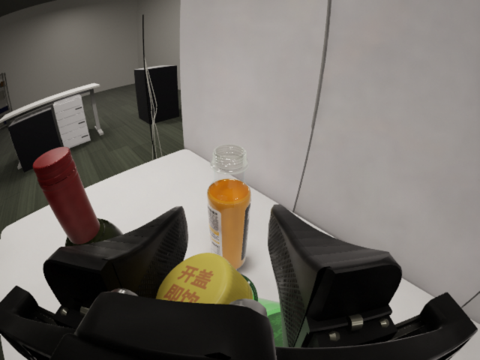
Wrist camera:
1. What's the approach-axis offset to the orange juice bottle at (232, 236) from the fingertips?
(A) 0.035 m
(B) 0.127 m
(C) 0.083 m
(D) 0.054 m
(B) 0.127 m
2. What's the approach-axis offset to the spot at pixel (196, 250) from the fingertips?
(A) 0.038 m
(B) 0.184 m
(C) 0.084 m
(B) 0.184 m
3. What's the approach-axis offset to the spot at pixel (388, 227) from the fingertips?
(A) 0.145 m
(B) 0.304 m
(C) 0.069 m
(A) 0.145 m
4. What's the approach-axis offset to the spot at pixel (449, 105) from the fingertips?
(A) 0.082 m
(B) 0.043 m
(A) 0.082 m
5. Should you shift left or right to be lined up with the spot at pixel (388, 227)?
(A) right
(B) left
(A) right
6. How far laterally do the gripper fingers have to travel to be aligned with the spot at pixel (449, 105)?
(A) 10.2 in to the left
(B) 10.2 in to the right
(B) 10.2 in to the right
